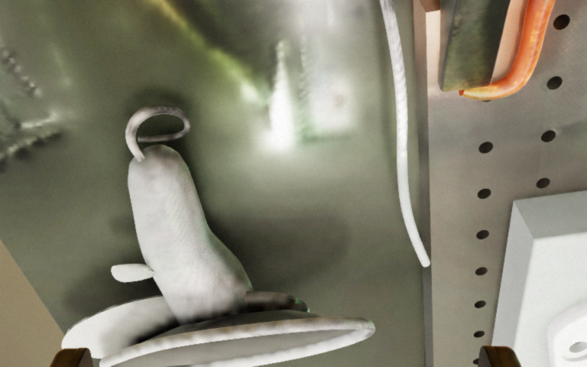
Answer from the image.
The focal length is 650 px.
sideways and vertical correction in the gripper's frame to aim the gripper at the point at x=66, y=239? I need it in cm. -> 10.3 centimetres to the left and 4.9 centimetres down.
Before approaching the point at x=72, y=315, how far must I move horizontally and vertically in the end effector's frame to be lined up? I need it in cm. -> 11.2 centimetres to the left and 10.2 centimetres down.
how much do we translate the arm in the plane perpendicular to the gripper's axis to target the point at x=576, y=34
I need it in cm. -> 10.1 centimetres to the right and 5.2 centimetres up.
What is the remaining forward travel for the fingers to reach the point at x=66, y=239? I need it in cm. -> 13.4 centimetres.
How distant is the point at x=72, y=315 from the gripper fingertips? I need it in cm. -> 21.1 centimetres.
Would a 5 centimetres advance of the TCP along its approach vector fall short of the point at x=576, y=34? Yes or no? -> Yes.
